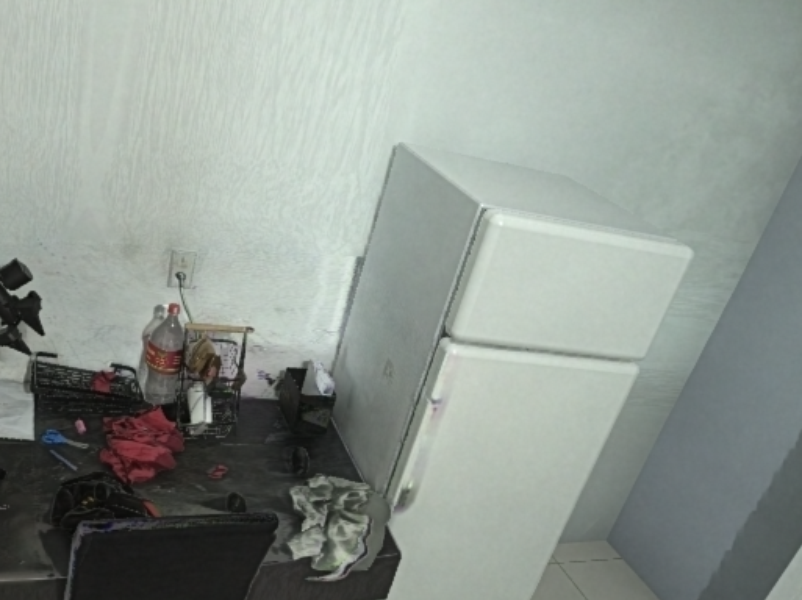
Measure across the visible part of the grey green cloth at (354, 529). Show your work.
Physical size ~ 22.3 cm
Edges: (301, 526), (384, 531)
Size in pixels = sqrt((384 - 301)**2 + (531 - 526)**2) = 83 px
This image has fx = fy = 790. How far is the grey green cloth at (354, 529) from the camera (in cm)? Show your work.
Depth = focal length * physical size / size in pixels = 790 * 22.3 / 83 = 212.3 cm
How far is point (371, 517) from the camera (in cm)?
208.9
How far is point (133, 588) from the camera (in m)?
1.75
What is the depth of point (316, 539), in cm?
202.1
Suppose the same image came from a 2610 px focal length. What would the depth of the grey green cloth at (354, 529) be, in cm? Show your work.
Depth = focal length * physical size / size in pixels = 2610 * 22.3 / 83 = 701.2 cm
